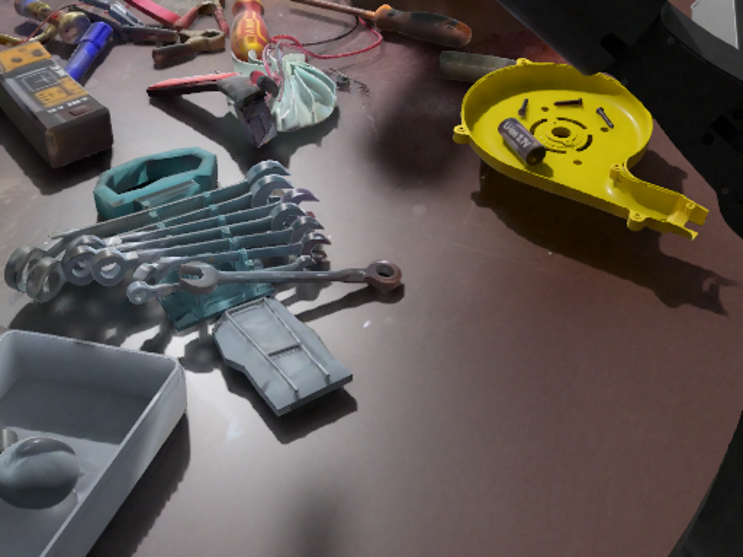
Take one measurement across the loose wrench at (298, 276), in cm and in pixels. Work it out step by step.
Real size: about 14.5 cm
Edge pixels: (200, 277), (401, 276)
Size in the image = sqrt((401 - 200)^2 + (277 - 276)^2) = 201 px
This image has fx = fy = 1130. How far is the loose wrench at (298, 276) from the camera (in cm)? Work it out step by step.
Distance = focal length * real size / size in the image = 1130 * 14.5 / 201 = 81.5 cm
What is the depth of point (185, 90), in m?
0.95
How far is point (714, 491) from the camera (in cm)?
138.2
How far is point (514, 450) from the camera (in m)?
0.71
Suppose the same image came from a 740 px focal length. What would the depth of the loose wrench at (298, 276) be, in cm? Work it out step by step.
Distance = focal length * real size / size in the image = 740 * 14.5 / 201 = 53.4 cm
